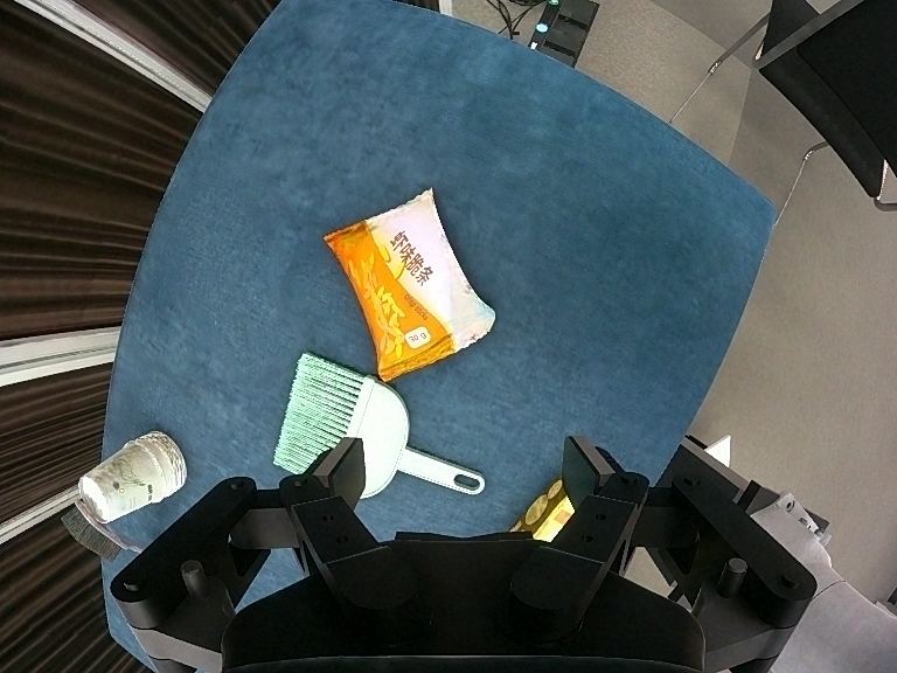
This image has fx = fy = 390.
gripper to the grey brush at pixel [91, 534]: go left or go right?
left
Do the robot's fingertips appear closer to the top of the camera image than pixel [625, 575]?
yes
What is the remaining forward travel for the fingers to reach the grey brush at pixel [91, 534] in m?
0.052m
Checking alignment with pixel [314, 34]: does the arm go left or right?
left
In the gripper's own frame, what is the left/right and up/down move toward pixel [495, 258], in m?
right 0.026m / up 0.092m
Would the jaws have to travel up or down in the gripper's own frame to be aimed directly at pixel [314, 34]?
up
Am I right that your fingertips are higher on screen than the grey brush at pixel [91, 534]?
yes
